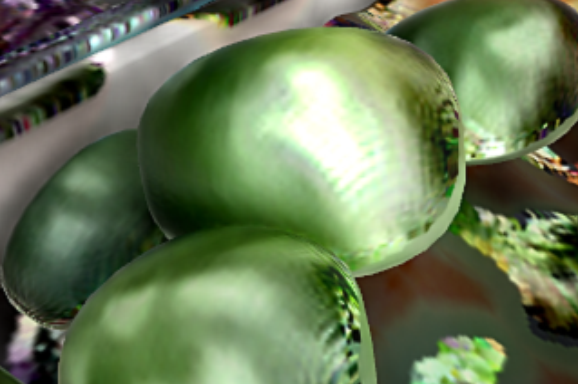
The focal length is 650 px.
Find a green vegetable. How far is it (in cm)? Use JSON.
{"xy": [296, 111], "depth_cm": 13.1}
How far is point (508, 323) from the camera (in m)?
0.216
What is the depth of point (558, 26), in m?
0.194
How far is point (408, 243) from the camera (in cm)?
14.4
